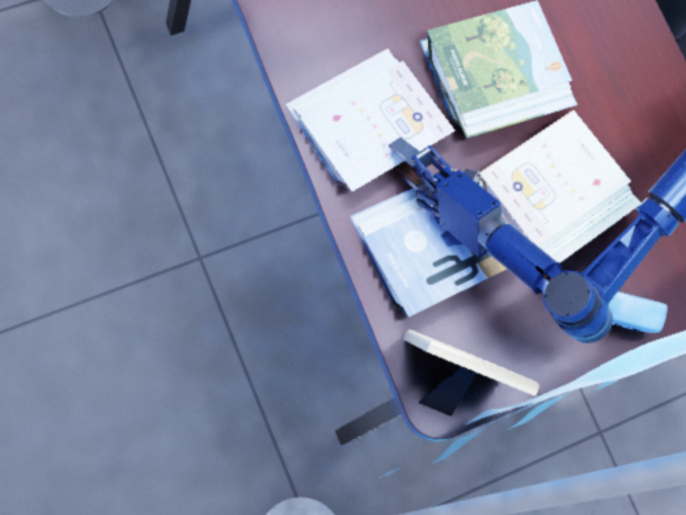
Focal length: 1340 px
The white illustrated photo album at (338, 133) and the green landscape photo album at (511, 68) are 0.27 m apart.
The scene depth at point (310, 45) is 1.91 m.
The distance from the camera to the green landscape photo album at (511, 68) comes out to 1.90 m.
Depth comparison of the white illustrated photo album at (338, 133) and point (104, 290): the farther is point (104, 290).
